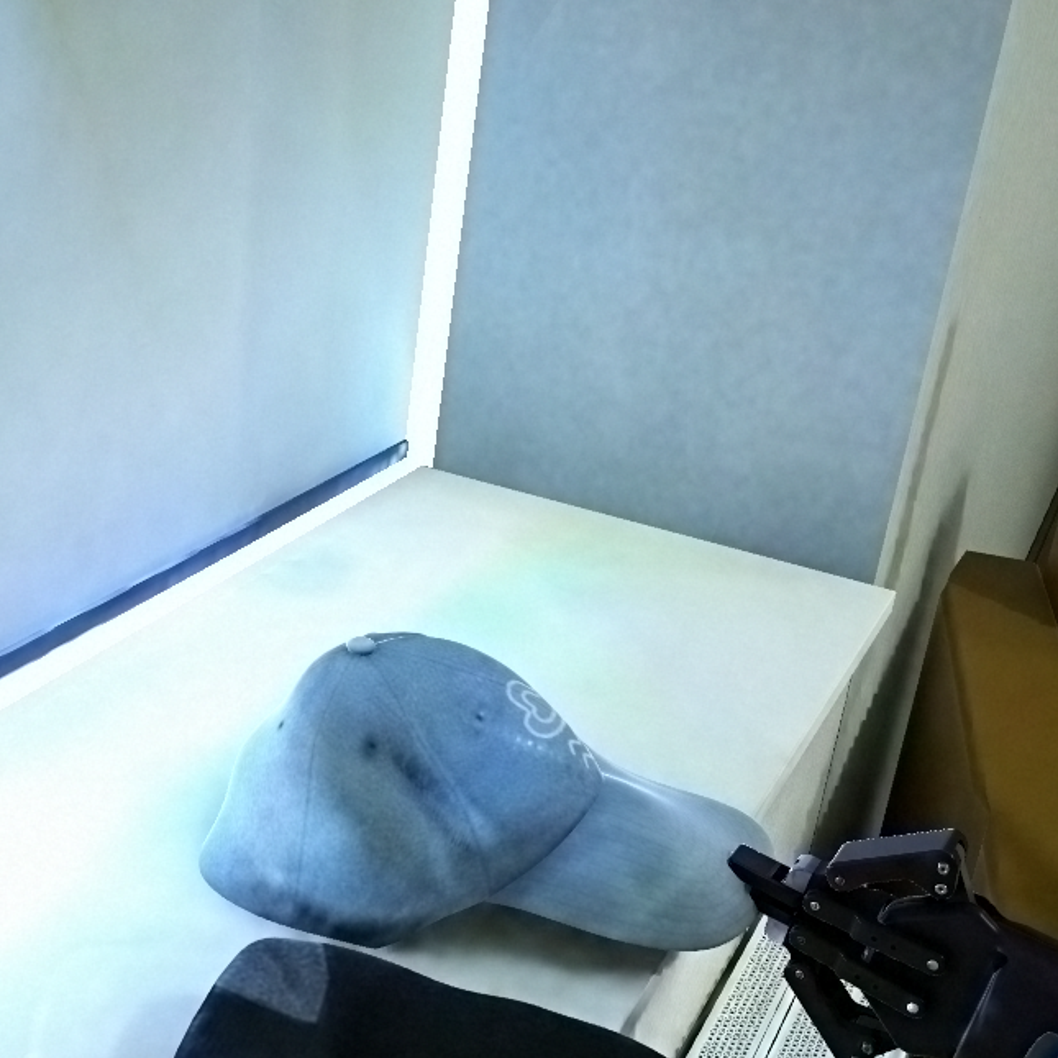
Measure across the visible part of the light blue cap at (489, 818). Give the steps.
Actual span ≈ 25.3 cm
Edge pixels: (243, 746), (750, 895)
Apparent span = √((750 − 243)² + (895 − 746)²) = 528 px
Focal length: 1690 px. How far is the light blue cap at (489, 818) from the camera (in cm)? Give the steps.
Depth = focal length × actual span / apparent span = 1690 × 25.3 / 528 = 81.0 cm
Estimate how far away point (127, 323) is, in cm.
95.7
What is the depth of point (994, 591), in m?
1.581
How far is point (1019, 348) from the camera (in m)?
1.913
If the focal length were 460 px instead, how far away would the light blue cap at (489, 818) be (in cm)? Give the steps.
Depth = focal length × actual span / apparent span = 460 × 25.3 / 528 = 22.0 cm
